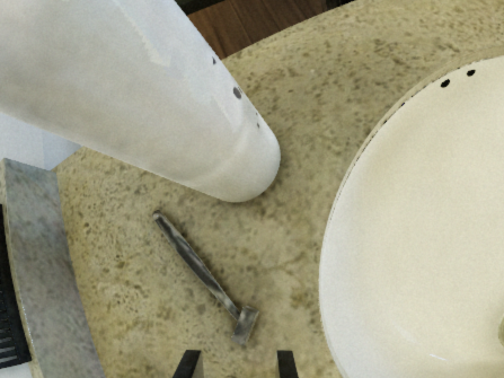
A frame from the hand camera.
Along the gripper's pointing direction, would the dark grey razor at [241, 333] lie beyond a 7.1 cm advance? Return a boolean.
True
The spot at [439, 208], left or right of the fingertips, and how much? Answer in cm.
right: 22.4
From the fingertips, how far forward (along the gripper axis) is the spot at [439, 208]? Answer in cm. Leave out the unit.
21.5
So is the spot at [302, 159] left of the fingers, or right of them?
right
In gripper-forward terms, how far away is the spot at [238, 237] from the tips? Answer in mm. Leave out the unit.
130
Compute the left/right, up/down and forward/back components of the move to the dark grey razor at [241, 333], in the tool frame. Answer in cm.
left: 0.3, down: 2.8, forward: 10.5
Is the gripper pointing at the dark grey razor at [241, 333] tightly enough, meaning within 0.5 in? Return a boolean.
False
